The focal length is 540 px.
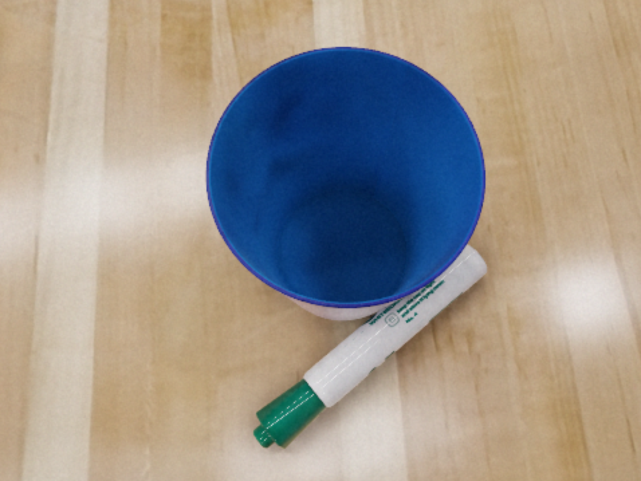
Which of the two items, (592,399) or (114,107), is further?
(114,107)

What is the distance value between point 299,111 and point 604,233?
16.0 cm

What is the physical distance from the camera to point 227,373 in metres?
0.236

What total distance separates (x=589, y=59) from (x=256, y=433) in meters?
0.247

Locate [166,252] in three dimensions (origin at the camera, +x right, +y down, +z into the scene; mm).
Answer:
(-70, 6, 252)

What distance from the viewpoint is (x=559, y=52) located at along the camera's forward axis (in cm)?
27.9

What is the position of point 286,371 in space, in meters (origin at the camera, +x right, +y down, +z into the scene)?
(-0.015, 0.057, 0.235)

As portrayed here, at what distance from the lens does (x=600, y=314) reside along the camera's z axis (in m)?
0.240

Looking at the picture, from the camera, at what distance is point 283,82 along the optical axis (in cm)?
17.5

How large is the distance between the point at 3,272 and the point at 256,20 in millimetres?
172

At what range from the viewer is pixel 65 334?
0.242 metres

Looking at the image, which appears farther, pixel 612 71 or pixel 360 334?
pixel 612 71

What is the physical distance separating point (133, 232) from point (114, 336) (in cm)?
4.8

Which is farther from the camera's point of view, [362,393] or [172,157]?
[172,157]

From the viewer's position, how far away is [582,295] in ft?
0.795

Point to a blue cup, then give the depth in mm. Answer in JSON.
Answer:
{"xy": [385, 178], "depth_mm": 231}

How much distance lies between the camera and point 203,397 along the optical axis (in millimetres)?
233

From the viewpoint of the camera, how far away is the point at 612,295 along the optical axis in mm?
242
